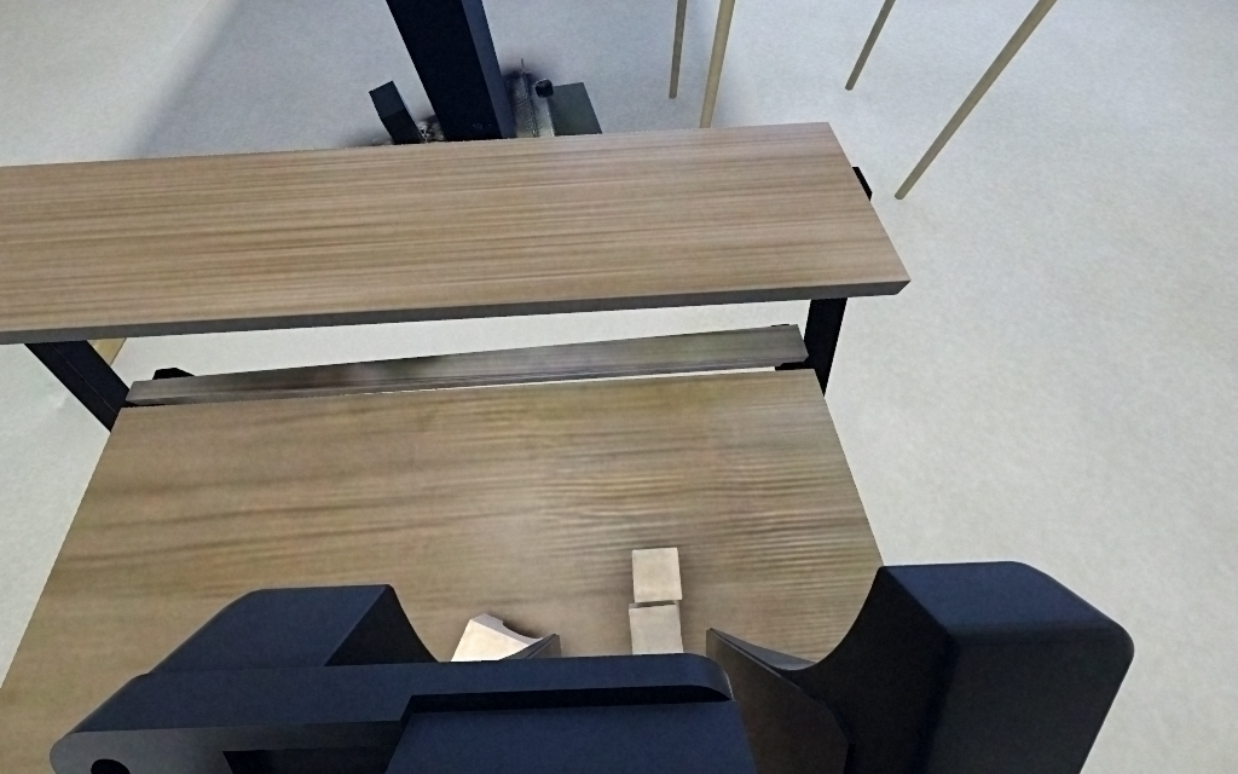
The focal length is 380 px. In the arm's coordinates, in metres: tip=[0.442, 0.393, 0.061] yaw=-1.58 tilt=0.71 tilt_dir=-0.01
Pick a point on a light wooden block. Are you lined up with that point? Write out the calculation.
Light wooden block: pixel (659, 573)
Where the gripper would land if it went straight down: (630, 598)
Offset right in the image ≈ 0.019 m
Offset up in the image ≈ 0.017 m
Image right, in the arm's axes = (cos(yaw), sin(yaw)) = (cos(-1.58), sin(-1.58)) = (-0.009, -1.000)
Image up, in the arm's axes = (-sin(yaw), cos(yaw)) = (1.000, -0.009)
Move = offset right × image right + offset up × image up = 0.019 × (-0.009, -1.000) + 0.017 × (1.000, -0.009) = (0.017, -0.019) m
Target = tip + move = (0.442, 0.393) + (0.017, -0.019) = (0.459, 0.374) m
Length of the move = √(0.017² + (-0.019)²) = 0.025 m
Lined up (within 0.02 m)? 0.025 ≥ 0.02, so no
